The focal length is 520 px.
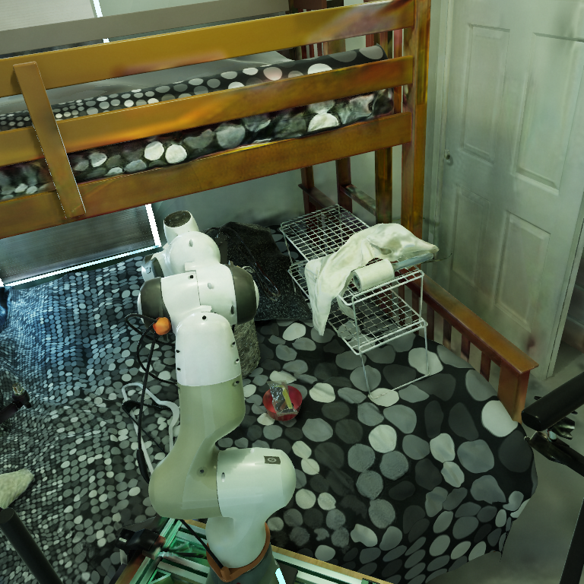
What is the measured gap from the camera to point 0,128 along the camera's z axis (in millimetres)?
1242

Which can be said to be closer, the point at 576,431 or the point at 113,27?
the point at 113,27

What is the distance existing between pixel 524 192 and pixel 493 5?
0.806 m

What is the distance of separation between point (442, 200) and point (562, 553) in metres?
1.835

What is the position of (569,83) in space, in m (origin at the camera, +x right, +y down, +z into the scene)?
(1.051, -0.791, 1.966)

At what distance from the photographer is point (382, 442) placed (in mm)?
1494

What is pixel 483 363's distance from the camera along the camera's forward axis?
5.338ft

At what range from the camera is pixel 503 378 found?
4.980 ft

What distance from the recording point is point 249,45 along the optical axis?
4.308 ft

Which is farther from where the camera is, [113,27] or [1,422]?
[113,27]

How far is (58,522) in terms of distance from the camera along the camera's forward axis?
1.339 metres

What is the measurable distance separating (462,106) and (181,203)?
148.0cm

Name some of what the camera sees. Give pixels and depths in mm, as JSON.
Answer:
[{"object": "clear plastic packet", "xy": [283, 398], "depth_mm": 1498}, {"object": "white clothes hanger", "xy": [172, 425], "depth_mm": 1563}, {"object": "white cloth", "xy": [404, 240], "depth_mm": 1481}]

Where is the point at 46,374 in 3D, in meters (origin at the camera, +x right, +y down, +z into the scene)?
(-0.866, 0.290, 1.825)

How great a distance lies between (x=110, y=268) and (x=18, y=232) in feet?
3.765

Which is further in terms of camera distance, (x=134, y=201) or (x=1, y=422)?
(x=134, y=201)

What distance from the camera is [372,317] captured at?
1.876 meters

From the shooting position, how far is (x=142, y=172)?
1.372 metres
